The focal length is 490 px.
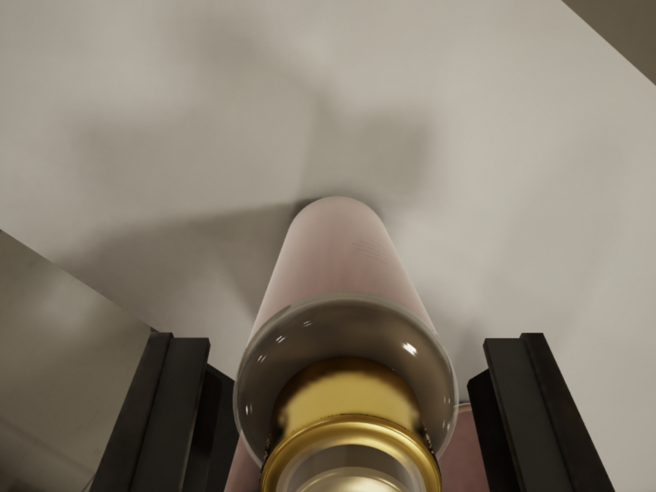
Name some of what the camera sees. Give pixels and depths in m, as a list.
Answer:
- pink spray bottle [387,357]: 0.084 m

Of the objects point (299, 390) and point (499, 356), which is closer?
point (299, 390)

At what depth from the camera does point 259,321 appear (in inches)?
3.83

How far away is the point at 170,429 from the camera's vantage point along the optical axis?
8.6cm

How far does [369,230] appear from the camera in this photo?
14.6 cm

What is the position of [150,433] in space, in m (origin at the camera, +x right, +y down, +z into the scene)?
(-0.031, 0.033, 0.086)

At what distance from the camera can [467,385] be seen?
0.112 m

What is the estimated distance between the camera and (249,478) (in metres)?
0.107

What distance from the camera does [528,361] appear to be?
0.096 metres

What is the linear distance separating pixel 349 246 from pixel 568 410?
0.191 feet

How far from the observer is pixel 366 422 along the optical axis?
66 mm

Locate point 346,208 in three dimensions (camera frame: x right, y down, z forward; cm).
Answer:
(0.6, -1.3, 17.0)

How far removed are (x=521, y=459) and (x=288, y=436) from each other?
0.137 ft

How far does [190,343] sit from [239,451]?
0.041m

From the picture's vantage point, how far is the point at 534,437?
85mm

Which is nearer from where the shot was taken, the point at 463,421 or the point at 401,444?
the point at 401,444
